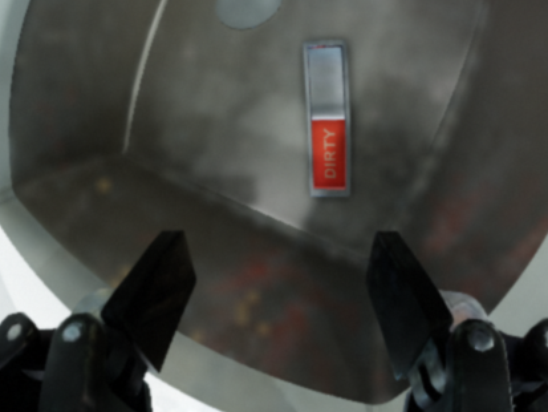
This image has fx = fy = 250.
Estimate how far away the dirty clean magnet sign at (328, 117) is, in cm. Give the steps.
Physical span ≈ 4.7 cm
Opposite edges: (306, 119), (350, 117)
Apparent span = √((350 - 306)² + (119 - 117)²) = 44 px
Depth = focal length · physical span / apparent span = 250 · 4.7 / 44 = 26.7 cm
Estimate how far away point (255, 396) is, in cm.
12.4
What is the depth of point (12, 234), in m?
0.122
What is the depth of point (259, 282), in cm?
22.3
